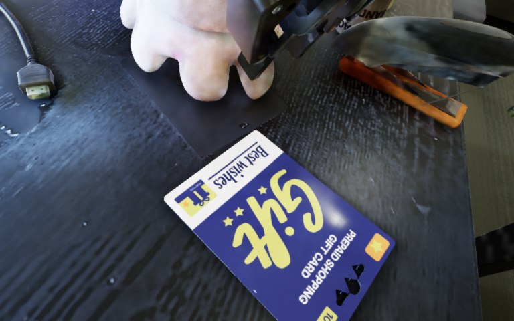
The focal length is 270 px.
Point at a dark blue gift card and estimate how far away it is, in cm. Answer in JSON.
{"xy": [286, 253], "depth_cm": 17.3}
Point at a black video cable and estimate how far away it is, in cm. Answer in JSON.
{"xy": [41, 79], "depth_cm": 21.6}
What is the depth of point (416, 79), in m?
0.273
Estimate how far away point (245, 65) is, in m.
0.210
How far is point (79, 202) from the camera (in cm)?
17.8
